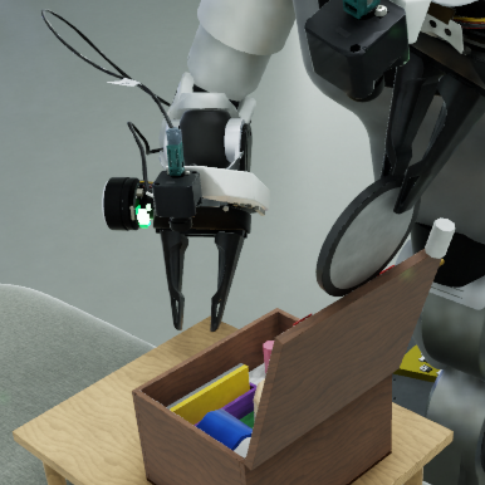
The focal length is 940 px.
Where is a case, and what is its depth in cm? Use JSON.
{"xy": [303, 411], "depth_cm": 53.3}
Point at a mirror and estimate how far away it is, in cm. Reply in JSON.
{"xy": [358, 241], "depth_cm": 47.1}
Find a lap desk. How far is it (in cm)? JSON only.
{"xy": [96, 422], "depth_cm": 70.4}
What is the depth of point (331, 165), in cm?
222.0
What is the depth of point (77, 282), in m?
1.824
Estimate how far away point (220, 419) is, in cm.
59.7
